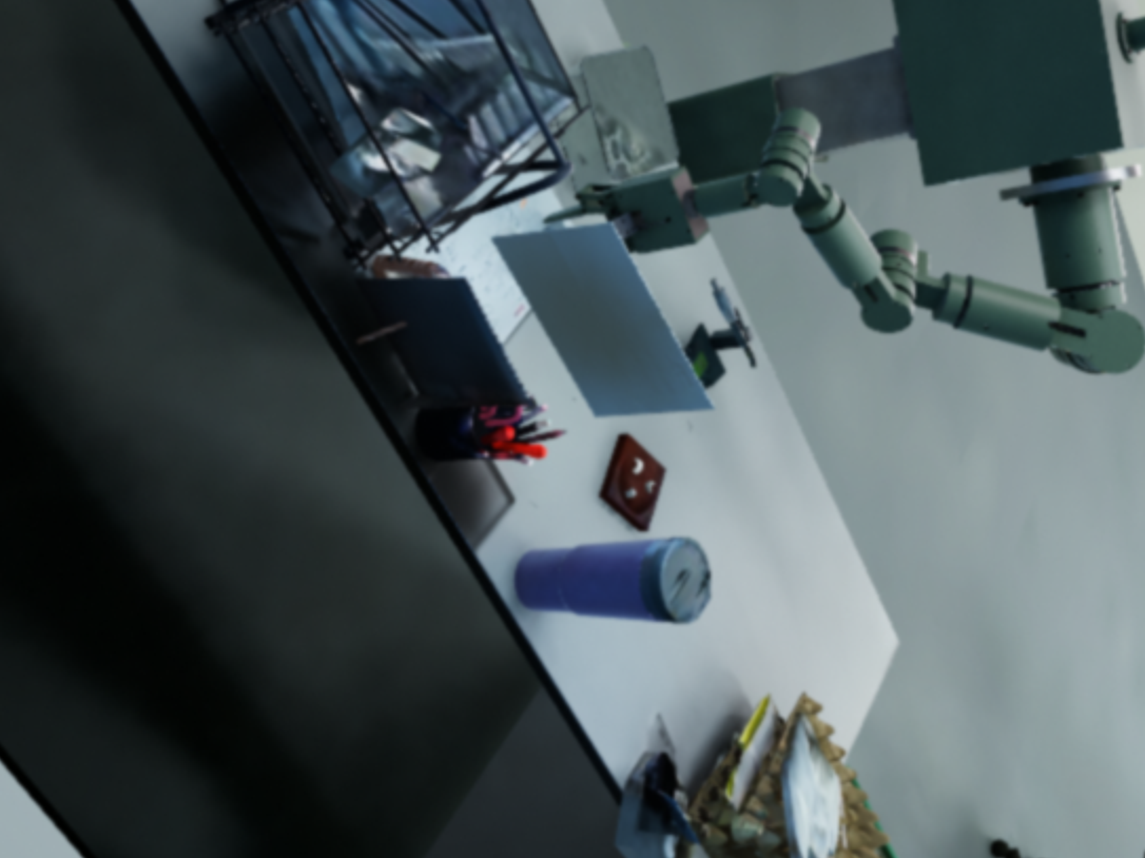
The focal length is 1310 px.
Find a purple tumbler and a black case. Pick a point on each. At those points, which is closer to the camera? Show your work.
Purple tumbler: pixel (614, 566), depth ~ 155.0 cm
Black case: pixel (671, 793), depth ~ 178.1 cm
Depths: 155.0 < 178.1
Closer to the camera: purple tumbler
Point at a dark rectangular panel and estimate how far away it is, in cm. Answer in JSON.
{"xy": [450, 334], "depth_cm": 142.1}
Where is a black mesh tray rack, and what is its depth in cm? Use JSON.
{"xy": [355, 74], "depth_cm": 128.8}
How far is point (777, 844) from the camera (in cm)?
176.7
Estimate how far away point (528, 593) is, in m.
1.64
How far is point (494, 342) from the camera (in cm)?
136.5
